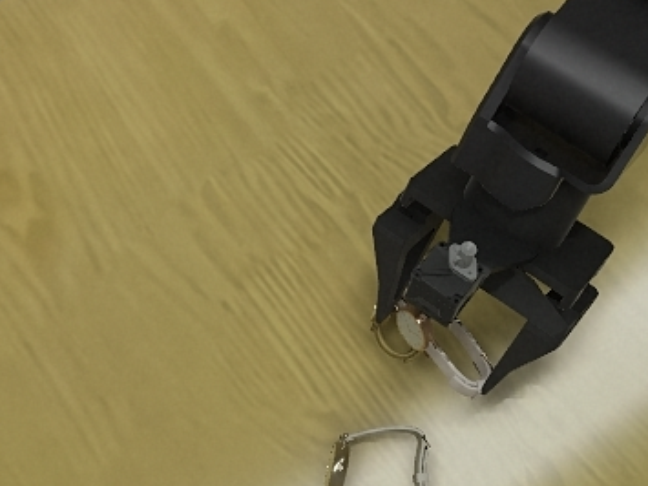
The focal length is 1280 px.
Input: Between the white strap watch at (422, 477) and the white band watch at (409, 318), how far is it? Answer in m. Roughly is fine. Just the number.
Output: 0.10
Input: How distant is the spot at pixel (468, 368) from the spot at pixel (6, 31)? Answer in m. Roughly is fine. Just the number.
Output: 0.37
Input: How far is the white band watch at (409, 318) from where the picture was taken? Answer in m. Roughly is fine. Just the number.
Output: 0.71
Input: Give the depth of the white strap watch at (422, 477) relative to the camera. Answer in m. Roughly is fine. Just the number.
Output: 0.73
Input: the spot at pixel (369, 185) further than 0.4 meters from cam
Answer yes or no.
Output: yes
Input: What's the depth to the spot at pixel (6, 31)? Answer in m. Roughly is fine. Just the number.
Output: 0.84
